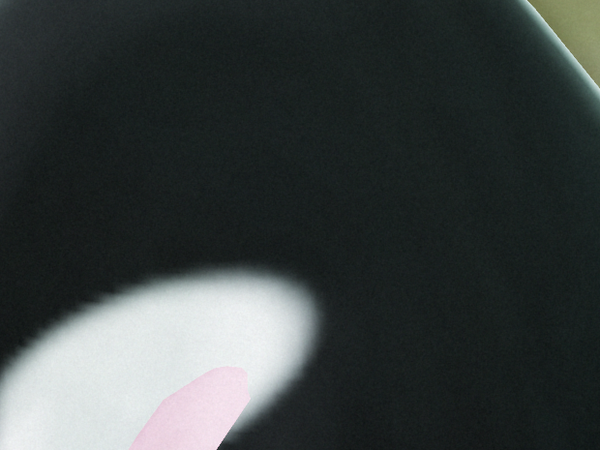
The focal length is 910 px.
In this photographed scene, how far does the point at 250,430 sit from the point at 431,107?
3.7 centimetres

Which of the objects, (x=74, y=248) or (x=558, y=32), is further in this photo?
(x=558, y=32)

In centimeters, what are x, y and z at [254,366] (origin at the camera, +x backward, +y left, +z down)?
(-9.2, 0.5, 1.4)

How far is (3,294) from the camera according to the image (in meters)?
0.101

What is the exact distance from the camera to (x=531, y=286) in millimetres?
85

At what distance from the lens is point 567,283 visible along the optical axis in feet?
0.282

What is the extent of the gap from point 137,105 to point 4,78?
0.017m

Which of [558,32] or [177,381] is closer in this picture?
[177,381]

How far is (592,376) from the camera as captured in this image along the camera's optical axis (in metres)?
0.085

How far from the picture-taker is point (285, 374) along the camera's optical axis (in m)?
0.090

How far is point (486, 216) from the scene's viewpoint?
3.41 inches

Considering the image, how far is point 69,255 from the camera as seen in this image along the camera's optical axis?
98mm

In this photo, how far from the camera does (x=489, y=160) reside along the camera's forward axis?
88mm

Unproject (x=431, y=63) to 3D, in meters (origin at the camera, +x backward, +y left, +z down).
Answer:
(-0.089, -0.013, -0.016)

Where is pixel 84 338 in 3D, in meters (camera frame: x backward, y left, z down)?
(-0.098, 0.023, 0.012)

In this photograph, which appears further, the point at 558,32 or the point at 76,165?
the point at 558,32

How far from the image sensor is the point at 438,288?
0.281 feet

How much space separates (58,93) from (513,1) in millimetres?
49

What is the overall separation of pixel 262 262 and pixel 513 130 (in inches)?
1.11

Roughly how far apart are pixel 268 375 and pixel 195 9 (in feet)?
0.126
